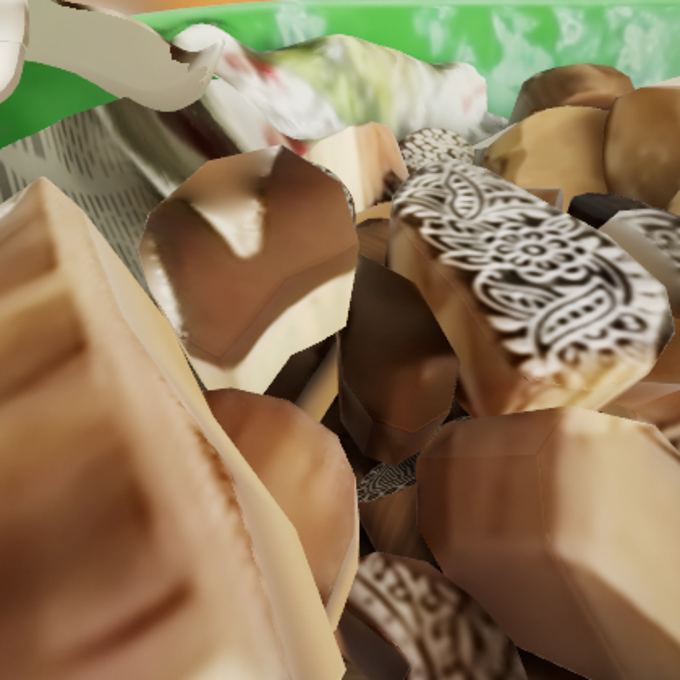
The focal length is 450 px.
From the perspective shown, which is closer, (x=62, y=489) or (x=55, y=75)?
(x=62, y=489)

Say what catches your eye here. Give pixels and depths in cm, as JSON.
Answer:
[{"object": "wooden stamp", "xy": [250, 297], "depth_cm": 7.1}]

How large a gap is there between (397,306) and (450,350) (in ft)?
0.052

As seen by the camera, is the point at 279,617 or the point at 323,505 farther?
the point at 323,505

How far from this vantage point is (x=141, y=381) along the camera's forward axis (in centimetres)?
4.0

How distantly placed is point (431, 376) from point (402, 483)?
2.6 cm

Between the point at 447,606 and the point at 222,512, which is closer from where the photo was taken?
the point at 222,512

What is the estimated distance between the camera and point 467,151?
0.208 meters

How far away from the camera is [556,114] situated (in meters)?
0.202

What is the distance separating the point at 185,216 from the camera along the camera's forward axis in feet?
0.253

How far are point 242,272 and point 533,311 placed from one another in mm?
60

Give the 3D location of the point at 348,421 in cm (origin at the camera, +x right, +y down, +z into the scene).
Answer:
(0.1, 2.1, 12.2)

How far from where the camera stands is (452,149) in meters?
0.206

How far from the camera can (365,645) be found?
0.095 meters

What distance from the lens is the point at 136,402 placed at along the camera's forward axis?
1.53 inches

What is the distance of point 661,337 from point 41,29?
0.134 m

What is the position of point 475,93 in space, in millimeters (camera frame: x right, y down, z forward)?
(69, -132, 243)

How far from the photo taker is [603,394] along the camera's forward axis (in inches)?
3.66
